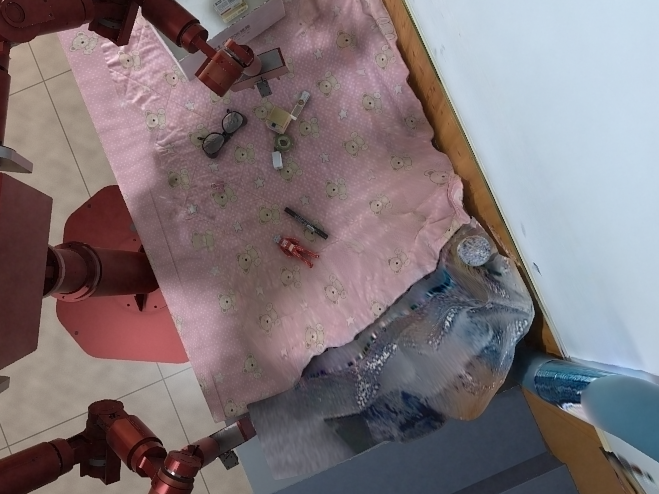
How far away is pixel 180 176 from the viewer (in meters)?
1.51

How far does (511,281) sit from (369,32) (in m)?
0.76

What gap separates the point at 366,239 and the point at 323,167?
0.23 meters

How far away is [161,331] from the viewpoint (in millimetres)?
1824

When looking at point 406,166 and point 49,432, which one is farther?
point 49,432

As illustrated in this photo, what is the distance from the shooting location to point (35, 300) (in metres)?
1.02

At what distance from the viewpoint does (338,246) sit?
1.47m

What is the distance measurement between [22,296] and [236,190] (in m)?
0.67

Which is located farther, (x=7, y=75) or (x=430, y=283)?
(x=430, y=283)

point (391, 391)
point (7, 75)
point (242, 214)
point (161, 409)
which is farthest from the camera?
point (161, 409)

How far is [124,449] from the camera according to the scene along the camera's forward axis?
0.99 meters

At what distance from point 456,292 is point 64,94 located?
1643 millimetres

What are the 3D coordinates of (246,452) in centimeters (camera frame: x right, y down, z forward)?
(-21.5, 53.7, 147.8)

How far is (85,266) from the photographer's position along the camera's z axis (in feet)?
4.38

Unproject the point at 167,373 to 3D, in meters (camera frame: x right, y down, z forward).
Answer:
(-0.582, 0.457, 2.052)

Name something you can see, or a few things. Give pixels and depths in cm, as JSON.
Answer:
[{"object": "black glasses", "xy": [216, 146], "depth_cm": 149.1}]

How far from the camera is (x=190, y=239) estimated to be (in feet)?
4.93

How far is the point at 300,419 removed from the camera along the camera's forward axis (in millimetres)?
1440
